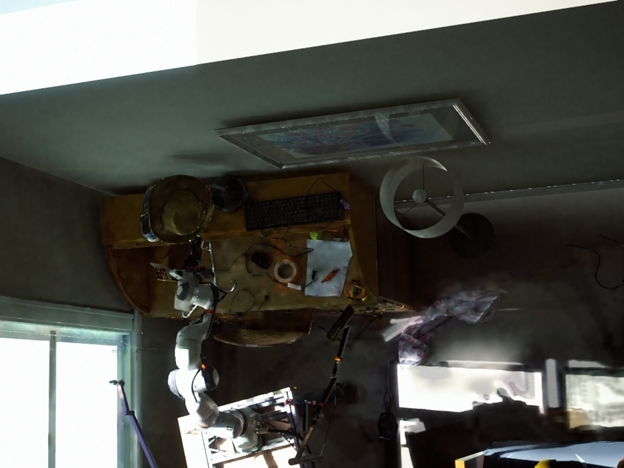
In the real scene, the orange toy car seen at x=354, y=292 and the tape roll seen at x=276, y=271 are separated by 0.4m, point to point.
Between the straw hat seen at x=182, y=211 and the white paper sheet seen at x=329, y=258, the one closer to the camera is the straw hat.
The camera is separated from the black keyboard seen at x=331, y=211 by 4.4m.
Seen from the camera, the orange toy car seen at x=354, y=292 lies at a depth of 4.8m.
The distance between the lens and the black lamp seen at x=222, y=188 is 4.5m.
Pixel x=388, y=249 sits 5.0m from the camera.
